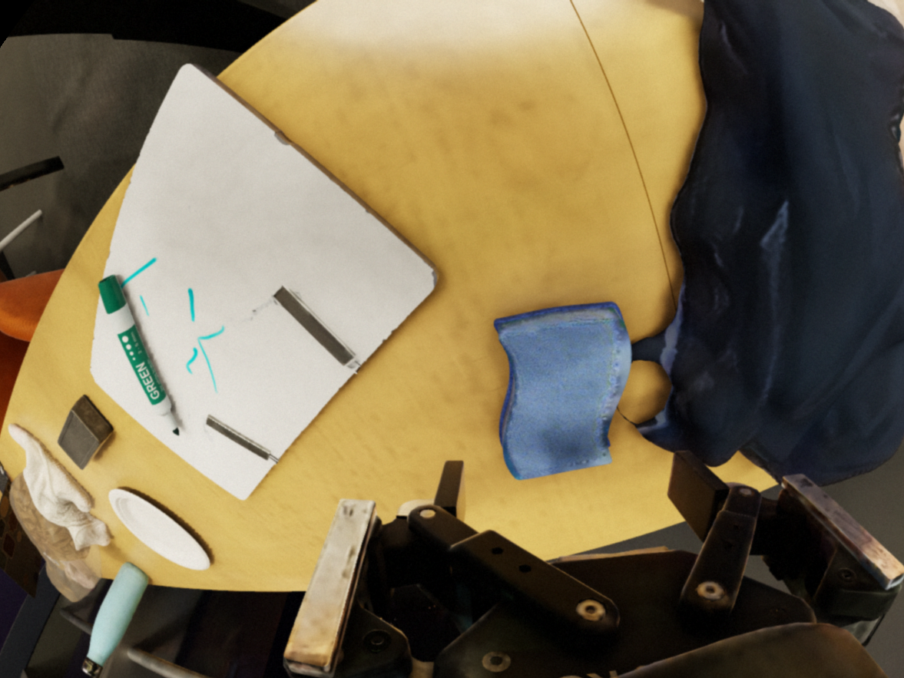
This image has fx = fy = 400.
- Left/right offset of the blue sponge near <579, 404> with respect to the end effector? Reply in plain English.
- Should be 18 millimeters to the right.
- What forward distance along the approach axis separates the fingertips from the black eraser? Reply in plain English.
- About 86 millimeters, forward only.
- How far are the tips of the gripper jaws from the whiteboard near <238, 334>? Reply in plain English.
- approx 209 millimeters
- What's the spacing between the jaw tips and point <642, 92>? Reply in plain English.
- 179 millimeters from the fingertips.
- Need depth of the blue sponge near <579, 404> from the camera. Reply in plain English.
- Estimated at 226 millimeters.
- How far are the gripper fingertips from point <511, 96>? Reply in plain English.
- 170 millimeters from the fingertips.
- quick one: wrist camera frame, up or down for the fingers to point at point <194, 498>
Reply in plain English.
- Looks like down.
